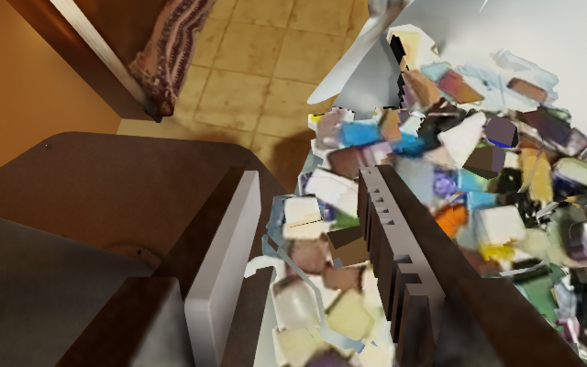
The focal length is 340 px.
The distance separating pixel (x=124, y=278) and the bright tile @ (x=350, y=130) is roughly 14.5 inches.
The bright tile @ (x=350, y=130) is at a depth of 4.9 inches.
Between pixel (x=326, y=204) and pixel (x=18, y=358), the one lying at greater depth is pixel (x=18, y=358).
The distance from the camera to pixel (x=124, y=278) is 15.5 inches.
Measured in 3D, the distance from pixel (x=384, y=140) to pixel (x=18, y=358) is 11.7 inches.
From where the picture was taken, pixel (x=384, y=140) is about 4.8 inches away.
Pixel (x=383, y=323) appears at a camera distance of 3.9 inches.
